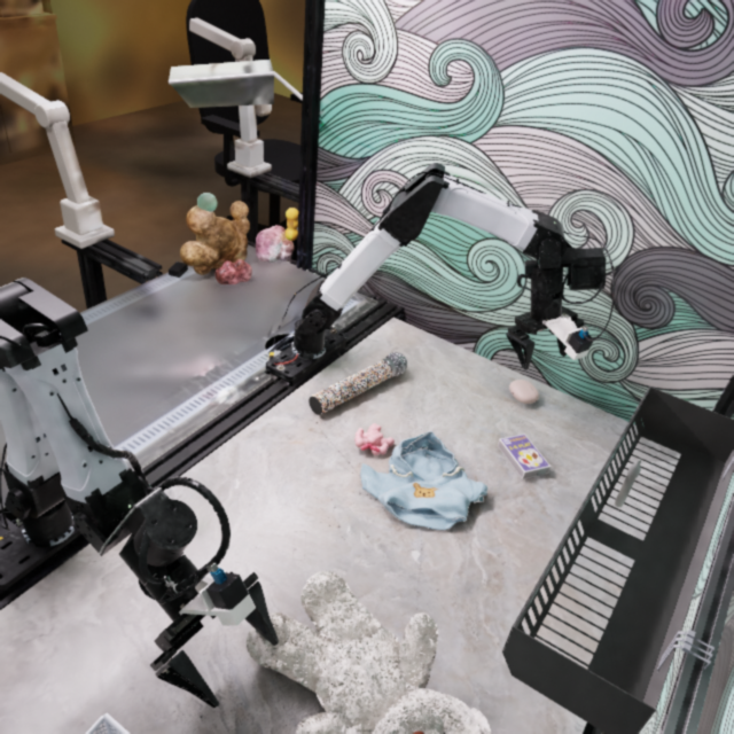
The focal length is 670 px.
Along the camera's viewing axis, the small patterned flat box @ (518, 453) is 121 cm out.
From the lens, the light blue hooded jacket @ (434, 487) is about 113 cm away.
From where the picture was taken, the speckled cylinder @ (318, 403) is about 124 cm away.
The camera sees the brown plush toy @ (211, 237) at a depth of 157 cm.
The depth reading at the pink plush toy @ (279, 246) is 170 cm.
